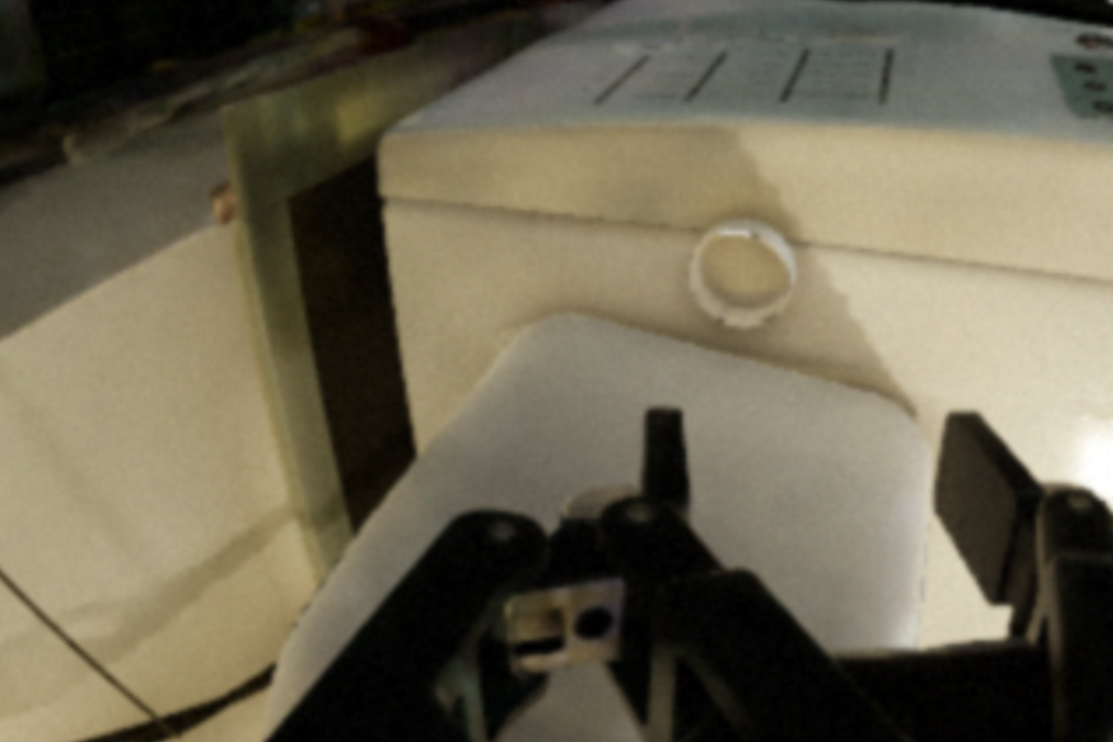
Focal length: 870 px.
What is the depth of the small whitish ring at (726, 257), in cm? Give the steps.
True size ~ 3.5 cm
Edge pixels: (686, 273), (793, 273)
Size in the image = 793 - 686 = 107 px
Distance from the camera = focal length * true size / size in the image = 870 * 3.5 / 107 = 28.5 cm
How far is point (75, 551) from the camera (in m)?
0.300
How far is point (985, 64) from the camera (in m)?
0.298
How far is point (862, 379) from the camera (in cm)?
28.7
